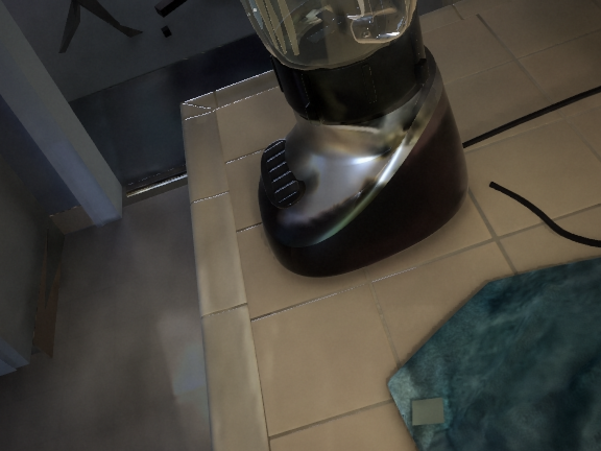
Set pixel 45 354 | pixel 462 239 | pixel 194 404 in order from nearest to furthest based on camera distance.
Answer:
pixel 462 239, pixel 194 404, pixel 45 354

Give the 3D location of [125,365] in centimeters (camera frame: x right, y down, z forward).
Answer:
(-47.1, 37.8, 175.4)

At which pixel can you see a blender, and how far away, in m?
(316,190), 0.534 m

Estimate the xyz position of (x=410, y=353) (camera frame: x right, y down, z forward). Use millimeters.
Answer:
(83, 97, 502)

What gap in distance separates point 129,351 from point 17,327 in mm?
301

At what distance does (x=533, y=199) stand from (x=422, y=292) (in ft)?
0.43

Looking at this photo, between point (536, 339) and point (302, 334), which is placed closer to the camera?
point (536, 339)

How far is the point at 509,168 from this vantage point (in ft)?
1.97

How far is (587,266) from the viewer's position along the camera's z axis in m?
0.50

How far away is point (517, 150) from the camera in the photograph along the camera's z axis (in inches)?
24.12

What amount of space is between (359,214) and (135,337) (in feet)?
4.66

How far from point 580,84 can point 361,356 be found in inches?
13.99

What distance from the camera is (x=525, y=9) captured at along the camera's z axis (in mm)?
756

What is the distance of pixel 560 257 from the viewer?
1.716 feet

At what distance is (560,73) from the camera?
0.67 metres

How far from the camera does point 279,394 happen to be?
0.51 metres

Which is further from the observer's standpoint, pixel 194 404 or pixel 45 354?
pixel 45 354

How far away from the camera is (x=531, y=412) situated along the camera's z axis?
0.43 meters
